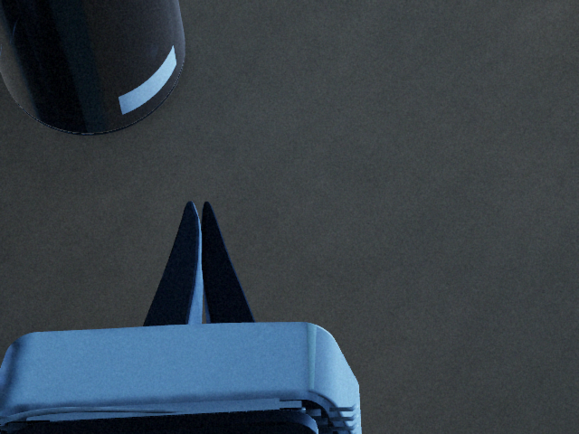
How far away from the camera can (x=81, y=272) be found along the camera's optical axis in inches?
29.70

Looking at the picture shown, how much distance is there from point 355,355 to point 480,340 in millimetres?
44

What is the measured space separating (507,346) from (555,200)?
5.6cm

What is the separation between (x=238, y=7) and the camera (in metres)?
0.79

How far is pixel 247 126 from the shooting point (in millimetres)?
771

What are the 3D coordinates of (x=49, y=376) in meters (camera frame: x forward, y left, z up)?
(0.441, 0.049, -0.032)

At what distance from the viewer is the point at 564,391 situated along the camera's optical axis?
2.427 ft

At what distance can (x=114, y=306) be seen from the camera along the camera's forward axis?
75.1cm

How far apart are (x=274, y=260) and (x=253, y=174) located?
1.29 inches

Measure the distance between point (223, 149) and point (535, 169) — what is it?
110 millimetres

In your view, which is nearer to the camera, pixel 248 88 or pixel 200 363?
pixel 200 363

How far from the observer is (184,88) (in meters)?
0.78

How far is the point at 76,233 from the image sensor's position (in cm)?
75.9

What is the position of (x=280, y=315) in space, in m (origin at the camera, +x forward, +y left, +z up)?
(0.749, 0.003, -0.034)

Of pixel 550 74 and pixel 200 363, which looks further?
pixel 550 74

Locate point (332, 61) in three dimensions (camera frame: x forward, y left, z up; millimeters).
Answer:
(778, -15, 56)

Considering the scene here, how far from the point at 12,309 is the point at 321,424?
1.081 feet

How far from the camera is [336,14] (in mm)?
784

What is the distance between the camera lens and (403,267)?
754 millimetres

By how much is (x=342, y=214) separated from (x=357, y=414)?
1.061 ft
